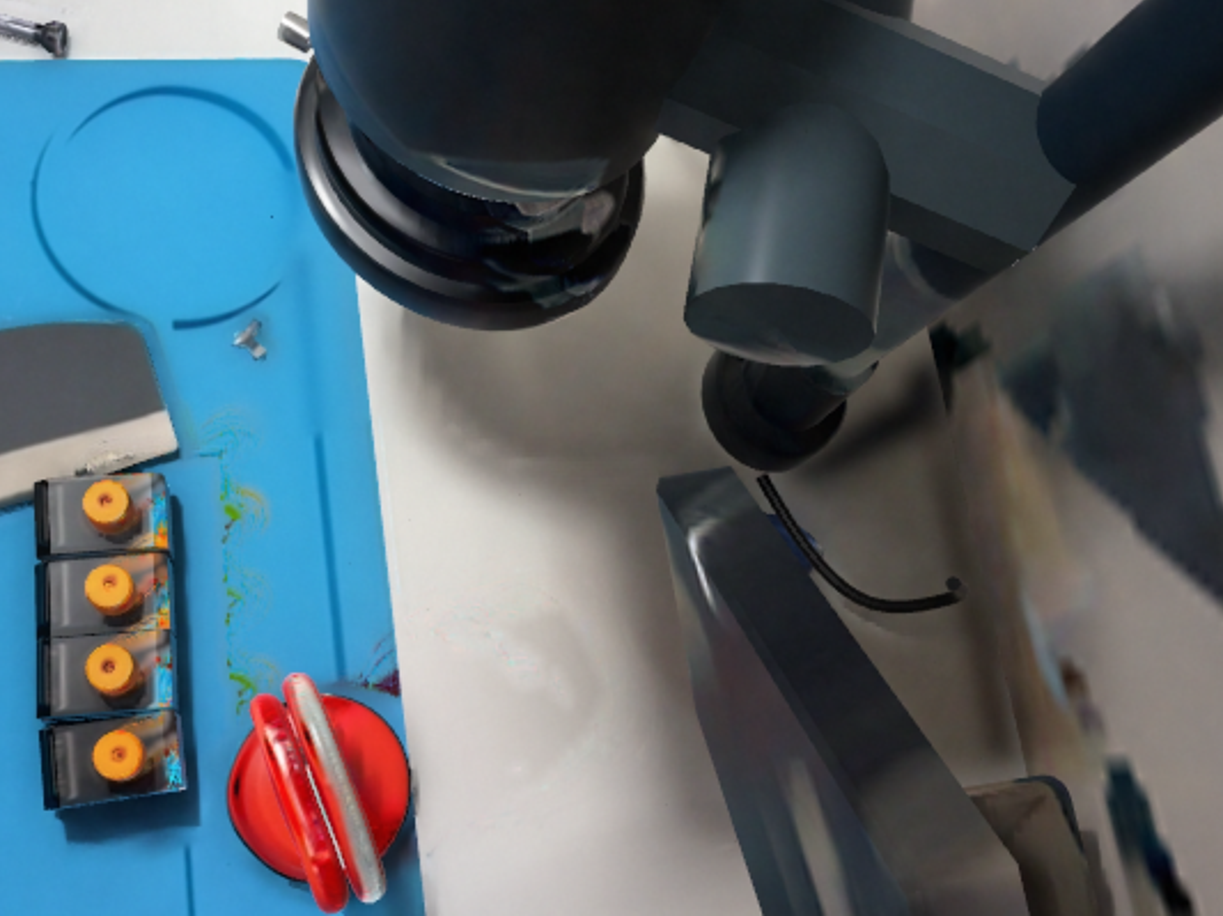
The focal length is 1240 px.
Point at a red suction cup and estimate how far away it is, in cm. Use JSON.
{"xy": [331, 788], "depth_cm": 31.3}
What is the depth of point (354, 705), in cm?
37.7
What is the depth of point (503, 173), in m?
0.26
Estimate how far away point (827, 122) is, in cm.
25.2
